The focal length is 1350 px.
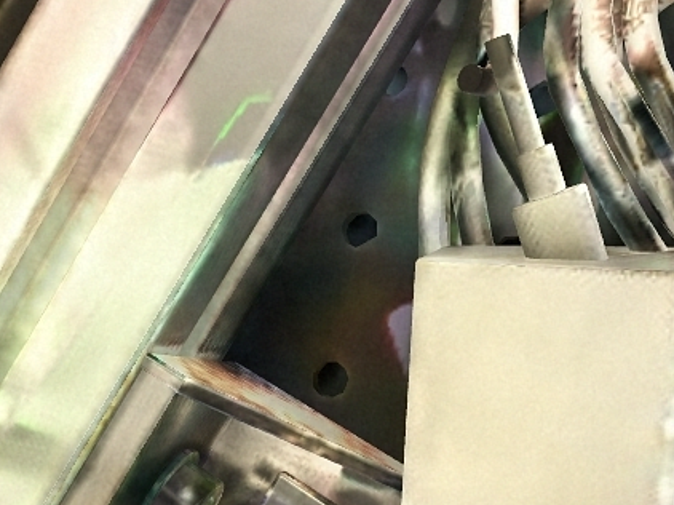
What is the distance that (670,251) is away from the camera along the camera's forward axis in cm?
19.2

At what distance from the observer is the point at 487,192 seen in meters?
0.22

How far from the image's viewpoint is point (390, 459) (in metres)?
0.21

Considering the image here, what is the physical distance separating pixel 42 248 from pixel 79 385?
0.03m

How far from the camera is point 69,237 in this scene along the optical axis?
7.92 inches

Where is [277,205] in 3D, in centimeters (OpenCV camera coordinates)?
(-0.9, -0.7, 20.7)

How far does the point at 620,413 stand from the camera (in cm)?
17.8

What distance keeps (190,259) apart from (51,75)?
33 millimetres

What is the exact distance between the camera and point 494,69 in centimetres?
18.8

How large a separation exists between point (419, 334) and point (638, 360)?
2.9cm

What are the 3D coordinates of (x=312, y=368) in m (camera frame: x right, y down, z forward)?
(-0.004, 0.019, 0.221)

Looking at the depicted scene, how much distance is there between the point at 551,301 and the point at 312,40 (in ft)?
0.15

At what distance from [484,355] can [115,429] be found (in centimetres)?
5.1

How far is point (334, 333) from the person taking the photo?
0.22m

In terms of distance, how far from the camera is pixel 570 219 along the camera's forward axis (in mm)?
186

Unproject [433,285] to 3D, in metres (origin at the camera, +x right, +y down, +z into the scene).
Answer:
(0.013, 0.004, 0.183)

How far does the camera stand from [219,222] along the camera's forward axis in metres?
0.18
